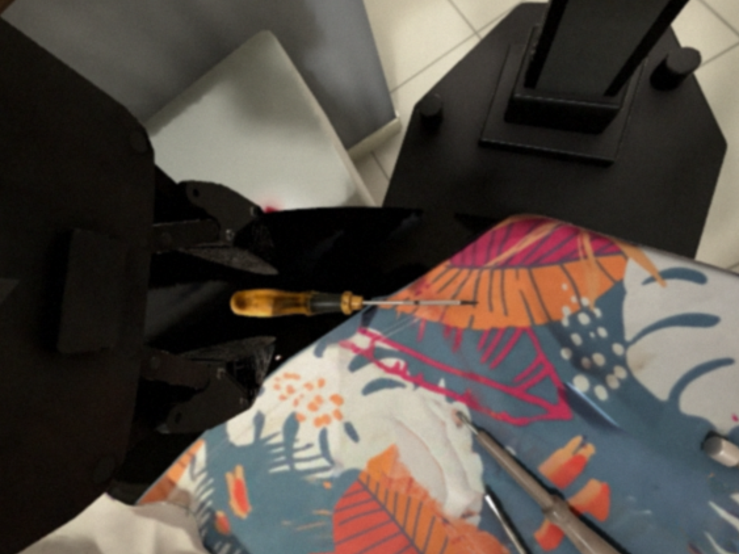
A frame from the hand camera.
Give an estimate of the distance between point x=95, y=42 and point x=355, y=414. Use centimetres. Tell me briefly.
approx 65.7 centimeters

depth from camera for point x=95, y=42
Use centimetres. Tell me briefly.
It's roughly 45.6 centimeters from the lens.

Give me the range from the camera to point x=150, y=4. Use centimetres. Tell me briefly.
44.8 centimeters from the camera.

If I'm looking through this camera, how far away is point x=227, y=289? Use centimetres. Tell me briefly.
Looks like 24.5 centimeters.

